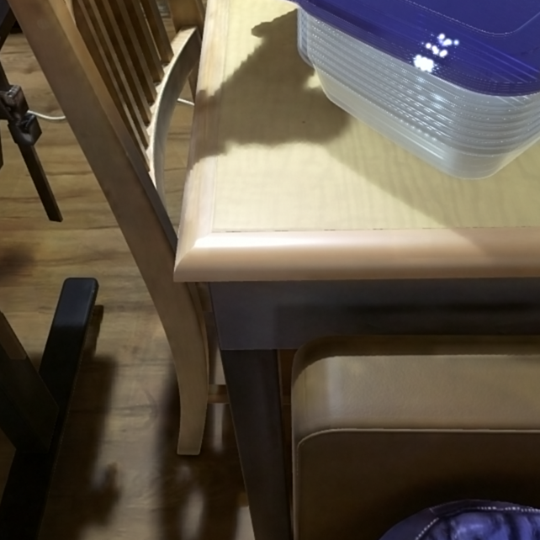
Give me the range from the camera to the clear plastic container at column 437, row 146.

45.2 cm

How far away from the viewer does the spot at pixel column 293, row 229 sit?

45.5 cm

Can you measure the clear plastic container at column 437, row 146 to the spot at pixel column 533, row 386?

17.5 cm

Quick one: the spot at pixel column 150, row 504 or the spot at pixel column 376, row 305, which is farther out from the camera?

the spot at pixel column 150, row 504

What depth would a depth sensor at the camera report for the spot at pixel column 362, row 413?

45.6 cm

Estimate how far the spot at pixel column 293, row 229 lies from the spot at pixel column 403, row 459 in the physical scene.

18.3 cm

